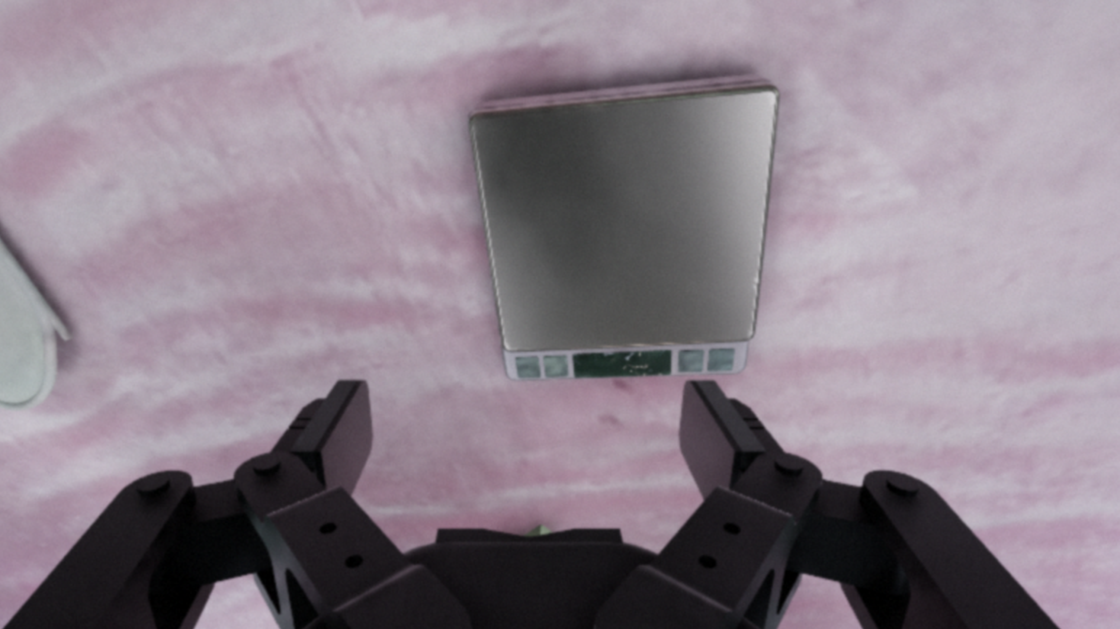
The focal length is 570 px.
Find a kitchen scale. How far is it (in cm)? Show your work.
Pixel: (606, 230)
Edges: (486, 249), (766, 221)
Span in pixels = √((766 − 486)² + (249 − 221)²) = 281 px
Real span ≈ 9.8 cm
Distance = focal length × real span ÷ span in pixels = 570 × 9.8 ÷ 281 = 19.9 cm
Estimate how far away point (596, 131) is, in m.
0.18
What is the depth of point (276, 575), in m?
0.10
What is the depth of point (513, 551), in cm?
9.1
